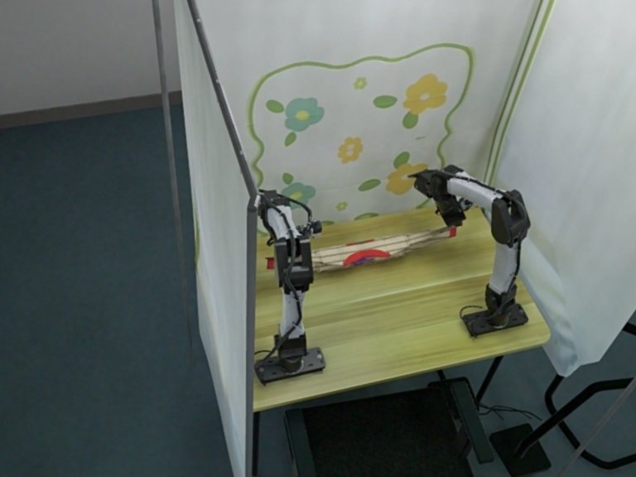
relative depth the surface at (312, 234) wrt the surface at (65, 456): -0.5 metres
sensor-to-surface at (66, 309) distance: 3.1 metres
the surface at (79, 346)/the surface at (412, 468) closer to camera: the surface at (412, 468)
